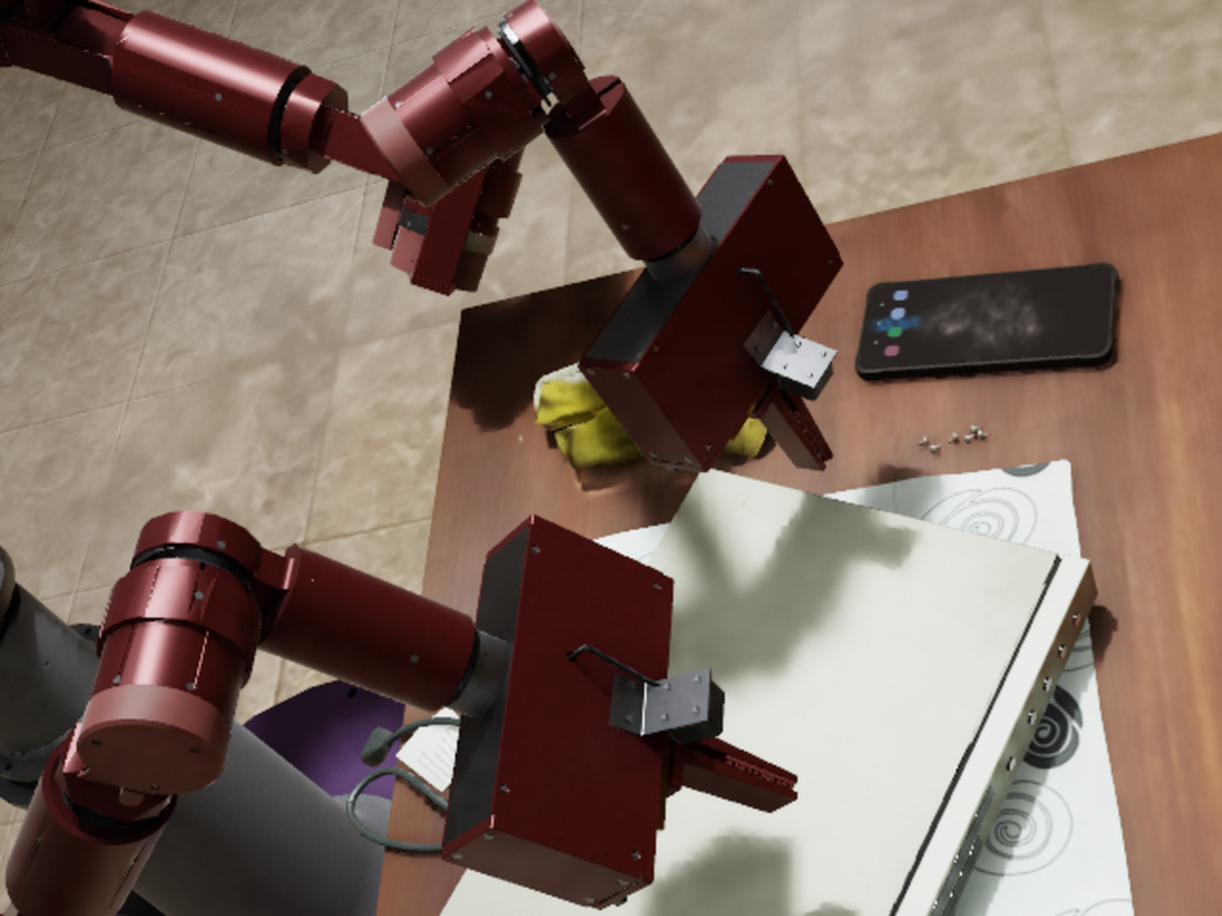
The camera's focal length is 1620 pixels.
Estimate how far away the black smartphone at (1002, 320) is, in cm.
108.0
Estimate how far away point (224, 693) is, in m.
0.62
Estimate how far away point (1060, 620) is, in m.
0.90
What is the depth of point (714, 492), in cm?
103.6
